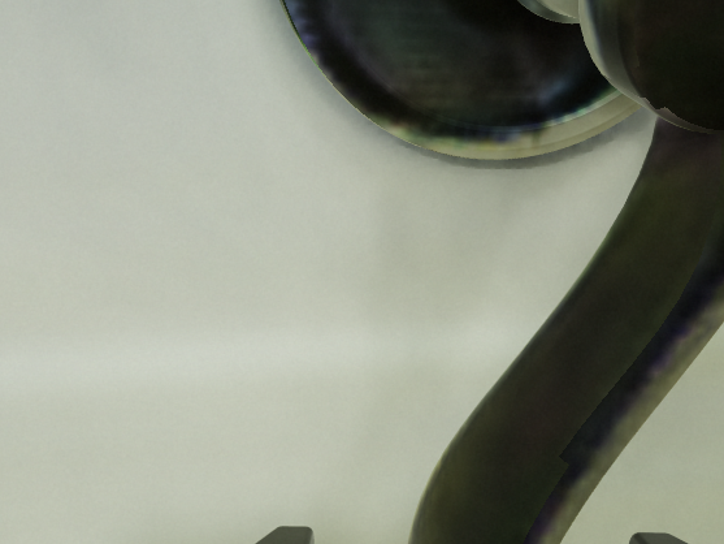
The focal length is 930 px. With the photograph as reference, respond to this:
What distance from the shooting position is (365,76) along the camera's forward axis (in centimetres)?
11.8

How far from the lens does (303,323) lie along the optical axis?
13.8cm

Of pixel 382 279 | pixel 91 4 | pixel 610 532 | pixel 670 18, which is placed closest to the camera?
pixel 670 18

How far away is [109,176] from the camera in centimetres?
12.1

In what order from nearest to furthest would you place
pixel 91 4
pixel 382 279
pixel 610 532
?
pixel 91 4 → pixel 382 279 → pixel 610 532

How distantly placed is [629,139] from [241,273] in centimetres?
6.0

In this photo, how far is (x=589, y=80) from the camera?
0.125 meters

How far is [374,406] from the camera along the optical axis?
14.9cm

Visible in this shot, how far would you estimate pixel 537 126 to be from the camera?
0.127 metres

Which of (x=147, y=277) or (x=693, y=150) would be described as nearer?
(x=693, y=150)

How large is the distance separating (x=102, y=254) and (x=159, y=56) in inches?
1.10

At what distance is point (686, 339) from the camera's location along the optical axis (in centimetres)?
8.7

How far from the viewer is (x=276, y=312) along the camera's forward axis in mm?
136

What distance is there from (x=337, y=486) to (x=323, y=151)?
59 mm

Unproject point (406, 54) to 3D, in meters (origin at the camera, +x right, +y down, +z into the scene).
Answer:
(0.006, -0.028, 0.118)

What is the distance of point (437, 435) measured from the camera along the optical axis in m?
0.155

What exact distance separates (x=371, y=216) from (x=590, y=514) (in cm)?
7.8

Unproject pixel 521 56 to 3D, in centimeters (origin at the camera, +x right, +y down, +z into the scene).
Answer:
(2.1, -2.8, 12.1)

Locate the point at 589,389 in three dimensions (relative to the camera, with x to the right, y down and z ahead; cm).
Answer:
(2.2, 1.1, 8.9)

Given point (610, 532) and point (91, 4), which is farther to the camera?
point (610, 532)

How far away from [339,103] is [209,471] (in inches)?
2.47

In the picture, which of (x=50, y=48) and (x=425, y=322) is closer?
(x=50, y=48)

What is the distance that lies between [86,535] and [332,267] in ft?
0.196
